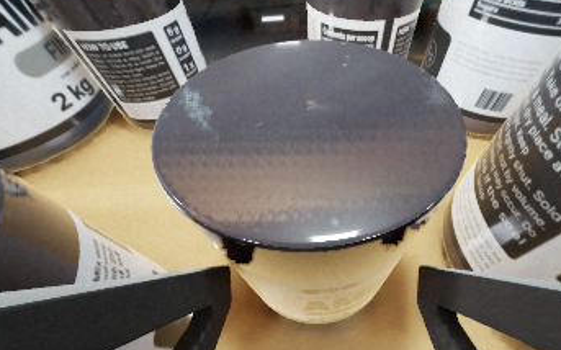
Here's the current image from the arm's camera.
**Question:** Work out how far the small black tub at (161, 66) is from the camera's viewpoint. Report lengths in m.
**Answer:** 0.219m.

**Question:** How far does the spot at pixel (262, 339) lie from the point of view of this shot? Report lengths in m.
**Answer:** 0.137m.

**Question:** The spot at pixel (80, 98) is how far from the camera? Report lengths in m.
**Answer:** 0.251m.

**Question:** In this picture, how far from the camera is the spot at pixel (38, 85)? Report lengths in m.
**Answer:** 0.224m.

